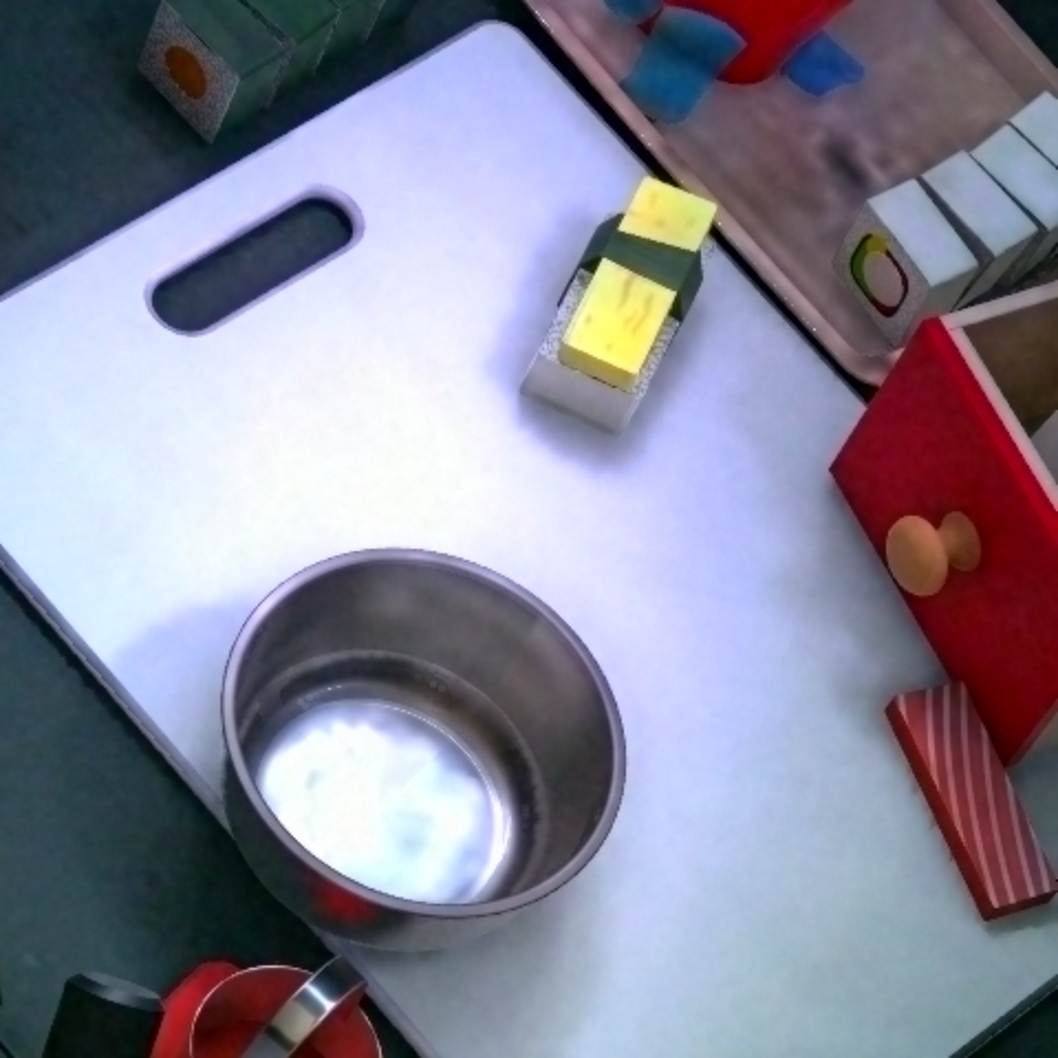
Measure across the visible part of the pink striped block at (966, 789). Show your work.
Real span ≈ 7.7 cm
Edges: (920, 690), (1024, 910)
Span in the image = sqrt((1024 - 920)^2 + (910 - 690)^2) = 243 px
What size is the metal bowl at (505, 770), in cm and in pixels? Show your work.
Real span ≈ 12.1 cm
Edges: (220, 750), (625, 750)
Span in the image = 625 - 220 = 405 px
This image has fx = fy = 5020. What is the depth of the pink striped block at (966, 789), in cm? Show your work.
Depth = focal length * real span / span in the image = 5020 * 7.7 / 243 = 159.1 cm
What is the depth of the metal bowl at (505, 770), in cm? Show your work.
Depth = focal length * real span / span in the image = 5020 * 12.1 / 405 = 150.0 cm
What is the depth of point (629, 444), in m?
1.580
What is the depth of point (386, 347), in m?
1.575
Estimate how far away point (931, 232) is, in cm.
161.4
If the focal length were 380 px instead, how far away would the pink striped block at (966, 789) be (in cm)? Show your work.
Depth = focal length * real span / span in the image = 380 * 7.7 / 243 = 12.0 cm
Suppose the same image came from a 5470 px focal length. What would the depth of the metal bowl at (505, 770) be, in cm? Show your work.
Depth = focal length * real span / span in the image = 5470 * 12.1 / 405 = 163.4 cm
